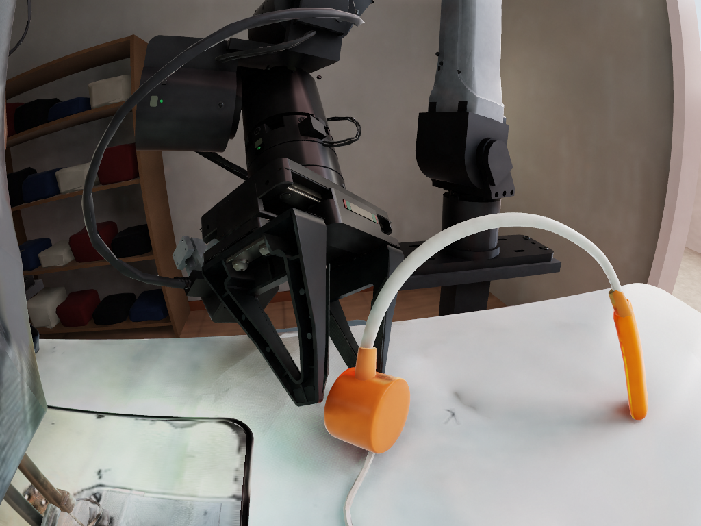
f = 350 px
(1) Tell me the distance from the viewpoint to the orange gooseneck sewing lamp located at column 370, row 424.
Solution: About 5.5 inches.
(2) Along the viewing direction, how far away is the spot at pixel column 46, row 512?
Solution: Close to 2.5 inches.
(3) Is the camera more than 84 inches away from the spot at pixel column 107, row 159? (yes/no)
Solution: No.
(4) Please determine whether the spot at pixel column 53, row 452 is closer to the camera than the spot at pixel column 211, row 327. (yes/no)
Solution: Yes.
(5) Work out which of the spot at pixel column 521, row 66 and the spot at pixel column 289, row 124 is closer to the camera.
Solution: The spot at pixel column 289, row 124 is the nearer one.
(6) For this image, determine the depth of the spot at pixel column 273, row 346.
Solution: The camera is 6.0 inches from the spot at pixel column 273, row 346.
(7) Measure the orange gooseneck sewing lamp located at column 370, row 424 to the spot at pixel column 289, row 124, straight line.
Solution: Roughly 6.4 inches.
